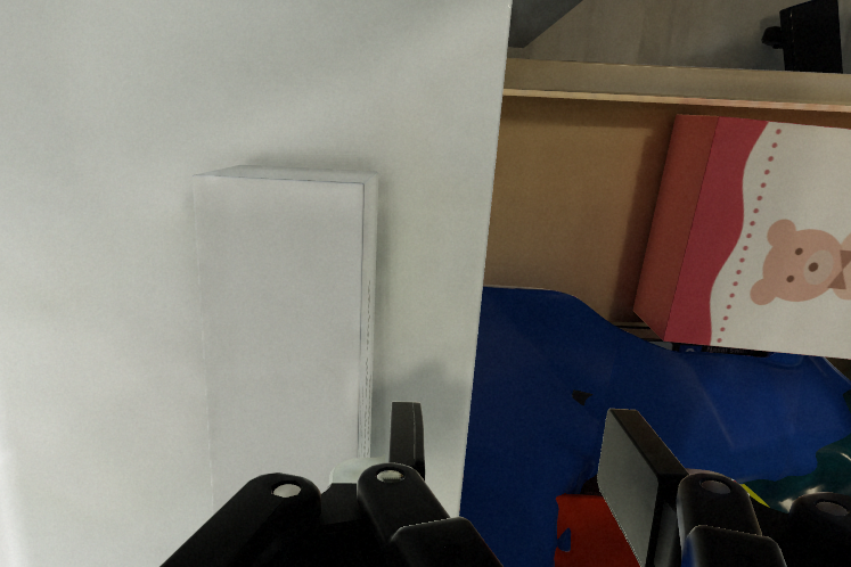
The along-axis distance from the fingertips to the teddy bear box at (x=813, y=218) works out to 9.3 inches.
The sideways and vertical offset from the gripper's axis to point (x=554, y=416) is 2.9 inches to the right and 4.0 inches down.
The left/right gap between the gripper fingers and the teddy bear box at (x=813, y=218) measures 8.1 inches to the right.
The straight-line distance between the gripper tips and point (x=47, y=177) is 8.6 inches.
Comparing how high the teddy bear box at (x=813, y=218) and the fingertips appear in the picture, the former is higher.
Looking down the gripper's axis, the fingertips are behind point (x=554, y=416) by 9.8 inches.
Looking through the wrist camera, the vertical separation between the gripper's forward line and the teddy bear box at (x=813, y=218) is 1.0 inches up.
